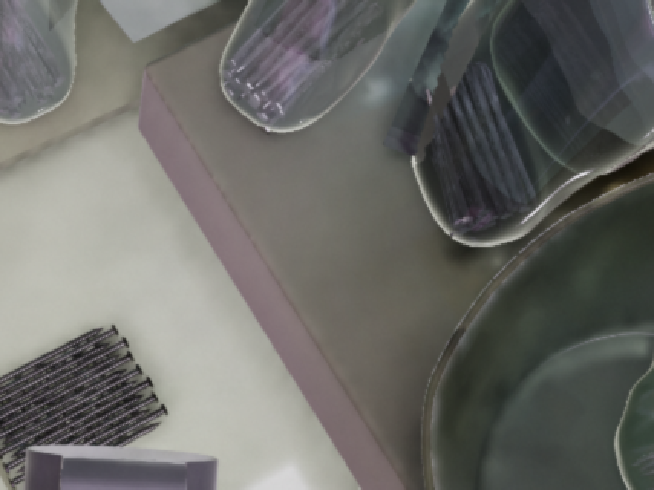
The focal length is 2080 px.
How far back from the lens is the nail at pixel x=37, y=406? Use a full sentence. From the look of it, the nail at pixel x=37, y=406 is 97.3 cm from the camera.
Depth of the surface at x=37, y=274 from the viewer? Use a full sentence. The image puts the surface at x=37, y=274 at a depth of 100.0 cm.
How distant is the surface at x=138, y=88 from the surface at x=37, y=274? Use a full sentence. A straight line from the surface at x=37, y=274 to the surface at x=138, y=88 would be 10.8 cm long.
Tell me the distance from the viewpoint to the surface at x=556, y=420. Use a full sentence. The range from the camera to the surface at x=556, y=420 is 92.9 cm.
